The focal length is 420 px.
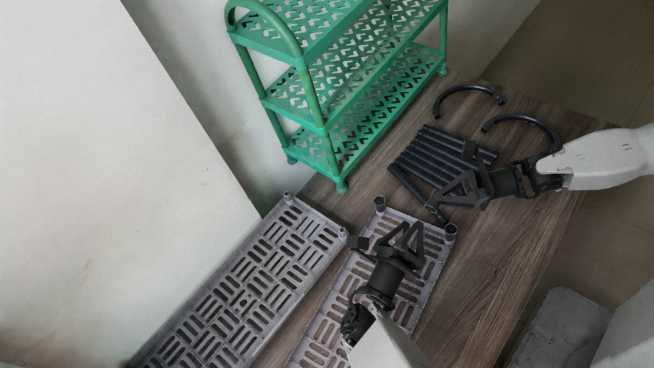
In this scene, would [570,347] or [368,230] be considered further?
[570,347]

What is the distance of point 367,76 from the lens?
0.955 meters

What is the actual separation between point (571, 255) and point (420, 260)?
118.1cm

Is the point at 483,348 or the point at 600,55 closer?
the point at 483,348

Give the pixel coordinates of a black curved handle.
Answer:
(487, 89)

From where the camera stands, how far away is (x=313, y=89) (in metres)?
0.810

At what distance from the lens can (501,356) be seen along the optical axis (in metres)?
1.489

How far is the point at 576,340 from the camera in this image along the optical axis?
1.253 meters

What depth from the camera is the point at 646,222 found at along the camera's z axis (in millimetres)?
1654

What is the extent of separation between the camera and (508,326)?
0.850 metres

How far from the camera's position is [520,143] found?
1.082 m

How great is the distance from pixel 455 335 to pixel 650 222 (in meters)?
1.302

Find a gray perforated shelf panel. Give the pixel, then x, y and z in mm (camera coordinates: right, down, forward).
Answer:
[346, 271], at (45, 203, 972)

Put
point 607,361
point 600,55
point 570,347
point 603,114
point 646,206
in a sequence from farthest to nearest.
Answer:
point 600,55
point 603,114
point 646,206
point 570,347
point 607,361

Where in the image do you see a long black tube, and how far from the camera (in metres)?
(411, 188), 1.040 metres

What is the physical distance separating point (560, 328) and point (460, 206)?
732 millimetres

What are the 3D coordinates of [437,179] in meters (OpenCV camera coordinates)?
(0.276, -0.012, 1.044)

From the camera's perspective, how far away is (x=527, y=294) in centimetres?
87.7

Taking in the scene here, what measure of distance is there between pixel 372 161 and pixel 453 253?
12.90 inches

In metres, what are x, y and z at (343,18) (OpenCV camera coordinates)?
(0.031, -0.310, 0.783)

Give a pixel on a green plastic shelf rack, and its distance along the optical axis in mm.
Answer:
(288, 43), 722 mm
